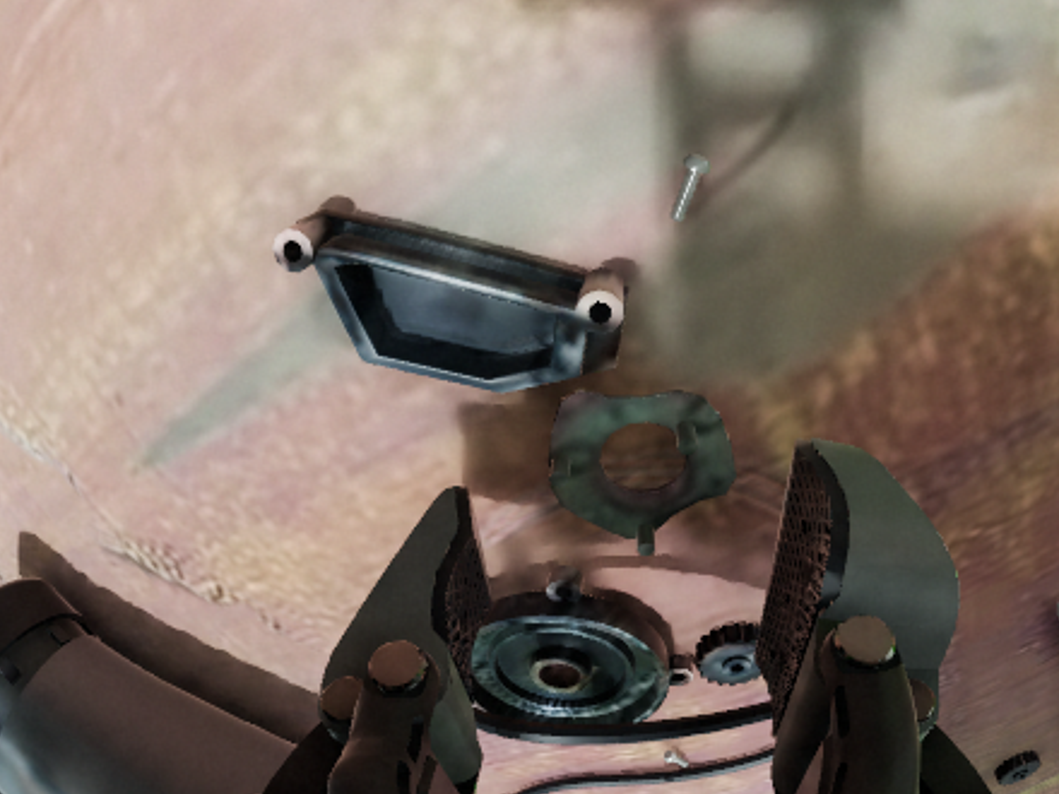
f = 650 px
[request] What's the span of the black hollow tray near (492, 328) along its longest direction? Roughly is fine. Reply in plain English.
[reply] My estimate is 5 centimeters.
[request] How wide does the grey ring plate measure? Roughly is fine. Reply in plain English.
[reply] It measures about 4 centimeters.
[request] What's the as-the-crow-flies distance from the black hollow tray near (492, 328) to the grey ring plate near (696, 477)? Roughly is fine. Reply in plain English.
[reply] ~5 centimeters
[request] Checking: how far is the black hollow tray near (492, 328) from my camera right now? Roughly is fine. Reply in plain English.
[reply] Depth: 12 centimeters.
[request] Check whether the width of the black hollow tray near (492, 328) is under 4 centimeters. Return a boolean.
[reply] true
